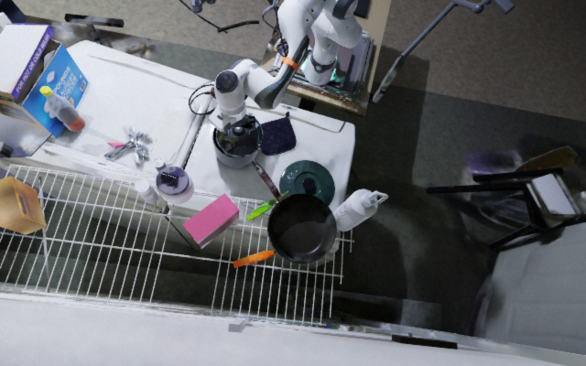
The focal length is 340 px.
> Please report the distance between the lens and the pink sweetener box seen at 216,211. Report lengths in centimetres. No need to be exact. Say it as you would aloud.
ninety-two centimetres
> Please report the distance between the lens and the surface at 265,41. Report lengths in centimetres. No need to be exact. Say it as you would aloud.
two hundred eighty-three centimetres
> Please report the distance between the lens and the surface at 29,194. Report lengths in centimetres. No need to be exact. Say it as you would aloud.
ninety-four centimetres
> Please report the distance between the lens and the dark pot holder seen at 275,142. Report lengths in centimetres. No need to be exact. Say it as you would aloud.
one hundred forty-nine centimetres
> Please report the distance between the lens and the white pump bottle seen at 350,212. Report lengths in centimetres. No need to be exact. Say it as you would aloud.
ninety-three centimetres
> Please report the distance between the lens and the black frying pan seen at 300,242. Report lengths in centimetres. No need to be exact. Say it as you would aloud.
one hundred six centimetres
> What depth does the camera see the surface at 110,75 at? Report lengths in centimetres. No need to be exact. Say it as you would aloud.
one hundred forty-eight centimetres
